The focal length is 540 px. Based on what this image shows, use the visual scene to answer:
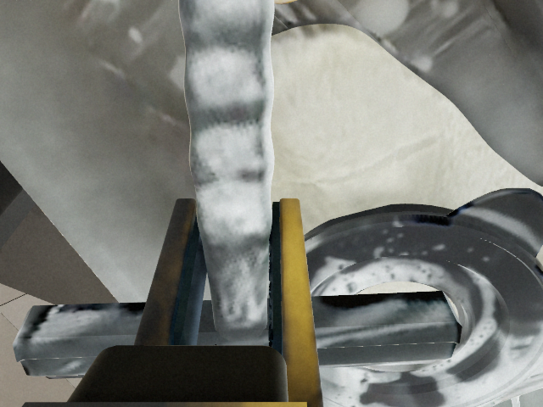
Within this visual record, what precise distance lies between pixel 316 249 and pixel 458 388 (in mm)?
112

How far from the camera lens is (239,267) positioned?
0.155 metres

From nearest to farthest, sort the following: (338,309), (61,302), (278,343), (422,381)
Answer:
(278,343)
(338,309)
(422,381)
(61,302)

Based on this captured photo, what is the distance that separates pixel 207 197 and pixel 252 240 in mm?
18

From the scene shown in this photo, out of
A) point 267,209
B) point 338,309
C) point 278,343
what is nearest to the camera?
point 278,343

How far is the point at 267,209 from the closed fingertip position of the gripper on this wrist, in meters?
0.024

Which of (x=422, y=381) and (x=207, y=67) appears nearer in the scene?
(x=207, y=67)

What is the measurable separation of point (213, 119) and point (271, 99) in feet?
0.049

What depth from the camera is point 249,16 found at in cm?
12.1

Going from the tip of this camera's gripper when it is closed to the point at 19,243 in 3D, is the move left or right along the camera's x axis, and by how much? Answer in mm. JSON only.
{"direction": "left", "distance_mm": 446}

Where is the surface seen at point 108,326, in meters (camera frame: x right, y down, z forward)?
(-0.052, 0.039, 0.175)

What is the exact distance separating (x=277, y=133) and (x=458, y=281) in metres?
0.098

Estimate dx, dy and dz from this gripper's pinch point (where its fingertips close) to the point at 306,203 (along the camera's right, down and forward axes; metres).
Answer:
(0.025, -0.007, 0.061)

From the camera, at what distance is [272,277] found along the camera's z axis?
13.6 centimetres

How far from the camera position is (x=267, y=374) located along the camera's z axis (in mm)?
61

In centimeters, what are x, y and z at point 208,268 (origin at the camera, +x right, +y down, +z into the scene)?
(-1.8, 1.9, 15.7)

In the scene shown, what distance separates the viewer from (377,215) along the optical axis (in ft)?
0.683

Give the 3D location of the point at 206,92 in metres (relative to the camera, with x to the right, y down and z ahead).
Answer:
(-0.015, -0.026, 0.128)

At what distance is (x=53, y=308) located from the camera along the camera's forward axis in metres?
0.182

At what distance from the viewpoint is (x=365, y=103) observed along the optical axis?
20.6 cm

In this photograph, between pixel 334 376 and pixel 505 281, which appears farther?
pixel 334 376

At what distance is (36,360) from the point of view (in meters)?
0.176

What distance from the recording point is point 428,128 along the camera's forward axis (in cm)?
21.5

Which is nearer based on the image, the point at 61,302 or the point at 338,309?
the point at 338,309

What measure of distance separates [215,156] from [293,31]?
87 millimetres

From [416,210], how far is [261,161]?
0.101 meters

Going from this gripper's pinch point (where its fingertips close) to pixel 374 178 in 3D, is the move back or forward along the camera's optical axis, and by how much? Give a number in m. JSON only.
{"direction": "forward", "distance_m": 0.047}
